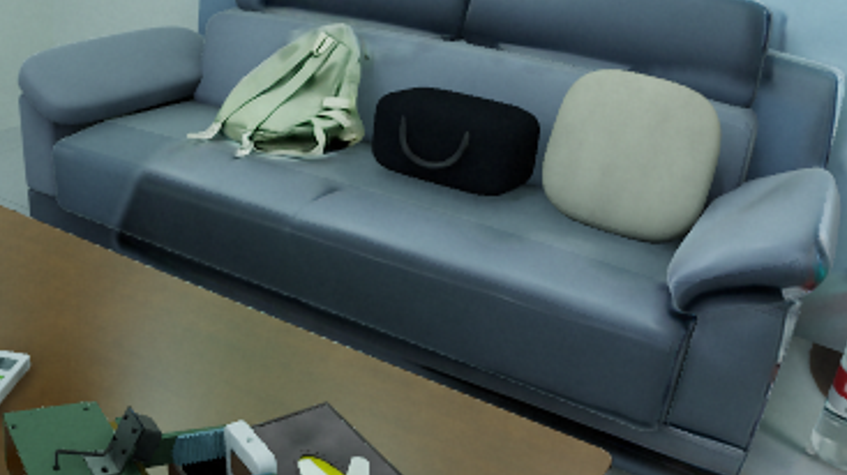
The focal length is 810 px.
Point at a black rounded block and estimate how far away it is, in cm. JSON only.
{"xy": [508, 139], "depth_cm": 163.8}
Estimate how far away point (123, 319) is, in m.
1.040
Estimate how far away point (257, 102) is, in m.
1.912
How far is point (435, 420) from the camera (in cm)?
89.6
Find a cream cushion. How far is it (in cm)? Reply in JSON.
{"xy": [624, 139], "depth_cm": 155.6}
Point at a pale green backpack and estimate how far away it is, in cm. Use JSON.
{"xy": [312, 74], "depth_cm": 192.8}
